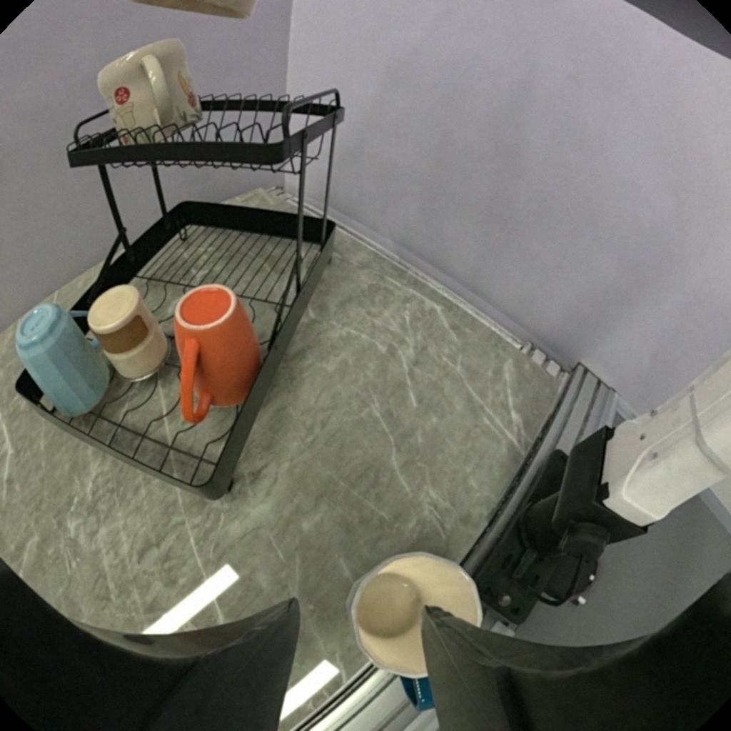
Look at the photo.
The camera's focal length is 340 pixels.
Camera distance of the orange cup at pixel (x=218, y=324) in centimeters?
About 25.2 centimeters.
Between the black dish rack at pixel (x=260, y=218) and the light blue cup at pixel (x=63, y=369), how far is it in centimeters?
About 36.7 centimeters.
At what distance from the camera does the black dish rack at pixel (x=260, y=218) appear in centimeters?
About 48.9 centimeters.
